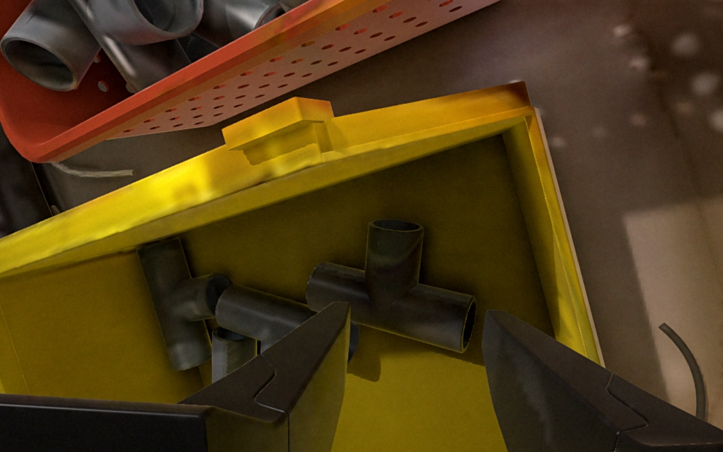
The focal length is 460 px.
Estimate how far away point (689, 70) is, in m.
0.139
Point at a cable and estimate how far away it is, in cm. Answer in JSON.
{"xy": [68, 170], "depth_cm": 27.5}
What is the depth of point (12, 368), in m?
0.180
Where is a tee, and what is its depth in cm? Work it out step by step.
Pixel: (387, 269)
Edge pixels: (383, 330), (414, 222)
Size in the image = √((414 − 383)² + (330 − 222)²) = 112 px
Physical size ≈ 4.4 cm
Depth = focal length × physical size / size in the image = 460 × 4.4 / 112 = 18.1 cm
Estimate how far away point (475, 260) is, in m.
0.175
